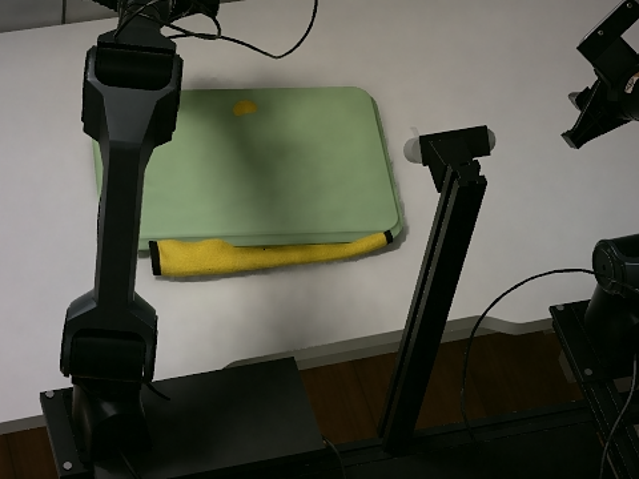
Give an estimate of the distance between the green tray @ (249, 196) and the spot at pixel (573, 198). Measure in m. A rough figure will do. Leave out the unit.
0.4
please estimate depth for the yellow towel @ (176, 253)
Measure in m. A rough figure will do. Leave out the unit.
2.4
Tell me how far into the scene the green tray @ (249, 196) sits, measured from the camera. Measure in m. A rough figure will do. Leave out the unit.
2.4
